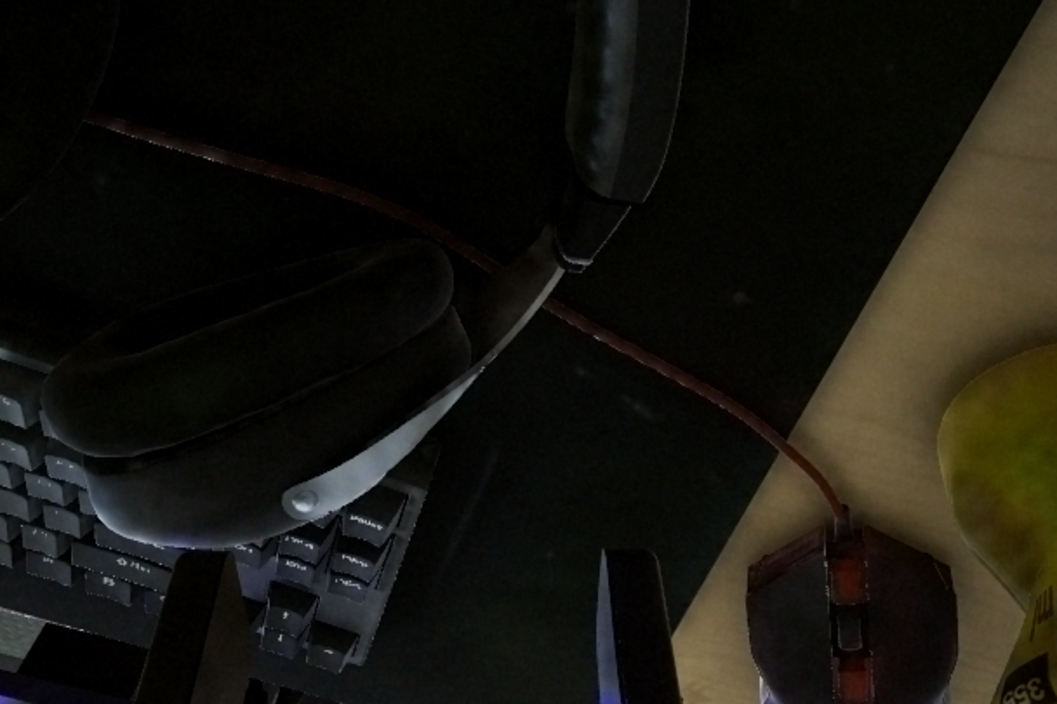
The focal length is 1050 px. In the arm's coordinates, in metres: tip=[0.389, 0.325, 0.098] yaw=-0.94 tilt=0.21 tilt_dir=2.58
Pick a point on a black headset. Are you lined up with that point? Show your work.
Black headset: at (200, 442)
Going straight down, the gripper lands at: (574, 60)
Error right in the picture ~ -0.071 m
Error up in the picture ~ -0.058 m
Picture right, in the arm's axes = (cos(yaw), sin(yaw)) = (cos(-0.94), sin(-0.94)) = (0.590, -0.808)
Picture up, in the arm's axes = (-sin(yaw), cos(yaw)) = (0.808, 0.590)
Move = error right * picture right + error up * picture up = -0.071 * (0.590, -0.808) + (-0.058) * (0.808, 0.590) = (-0.089, 0.023) m
Target = tip + move = (0.389, 0.325) + (-0.089, 0.023) = (0.300, 0.348) m
Distance to move = sqrt((-0.089)**2 + 0.023**2) = 0.092 m
Lined up (within 0.02 m)? 0.092 >= 0.02, so no
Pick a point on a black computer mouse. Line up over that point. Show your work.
Black computer mouse: at (861, 647)
Going straight down, the gripper lands at: (574, 60)
Error right in the picture ~ 0.110 m
Error up in the picture ~ -0.183 m
Picture right, in the arm's axes = (cos(yaw), sin(yaw)) = (cos(-0.94), sin(-0.94)) = (0.590, -0.808)
Picture up, in the arm's axes = (-sin(yaw), cos(yaw)) = (0.808, 0.590)
Move = error right * picture right + error up * picture up = 0.110 * (0.590, -0.808) + (-0.183) * (0.808, 0.590) = (-0.083, -0.197) m
Target = tip + move = (0.389, 0.325) + (-0.083, -0.197) = (0.306, 0.128) m
Distance to move = sqrt((-0.083)**2 + (-0.197)**2) = 0.214 m
Lined up before the move (within 0.02 m)? 0.214 >= 0.02, so no
